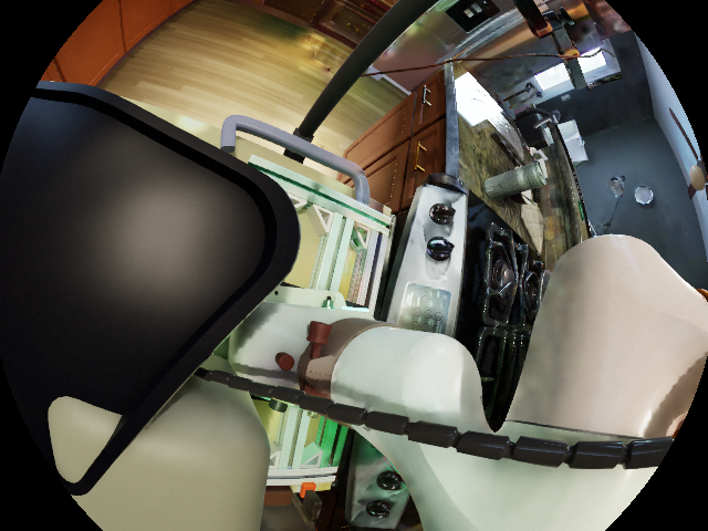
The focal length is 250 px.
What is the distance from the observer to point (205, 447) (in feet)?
0.358

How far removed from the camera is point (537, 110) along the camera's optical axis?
2.461 feet

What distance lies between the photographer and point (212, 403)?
0.140m

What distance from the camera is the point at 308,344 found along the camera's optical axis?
0.236m

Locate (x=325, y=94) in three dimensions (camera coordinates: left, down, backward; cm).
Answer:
(4.3, -25.9, -31.9)

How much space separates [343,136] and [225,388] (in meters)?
1.589

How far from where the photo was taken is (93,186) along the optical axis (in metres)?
0.087

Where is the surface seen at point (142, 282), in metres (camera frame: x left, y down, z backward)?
(0.120, 0.010, -0.107)

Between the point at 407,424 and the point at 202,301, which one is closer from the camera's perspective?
the point at 407,424

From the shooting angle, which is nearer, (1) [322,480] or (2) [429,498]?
(2) [429,498]

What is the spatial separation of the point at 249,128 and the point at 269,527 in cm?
109.8

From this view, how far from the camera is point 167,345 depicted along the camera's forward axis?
112mm

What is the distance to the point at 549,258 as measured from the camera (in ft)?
2.536

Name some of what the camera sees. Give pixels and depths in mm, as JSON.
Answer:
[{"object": "stove grate", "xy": [486, 295], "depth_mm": 446}, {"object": "stove knob", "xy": [439, 215], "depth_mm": 463}]

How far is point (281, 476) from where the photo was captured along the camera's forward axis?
0.997 ft

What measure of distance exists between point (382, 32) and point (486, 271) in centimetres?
45.1

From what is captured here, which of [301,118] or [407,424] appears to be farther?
[301,118]

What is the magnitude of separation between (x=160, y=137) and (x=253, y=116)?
1380mm
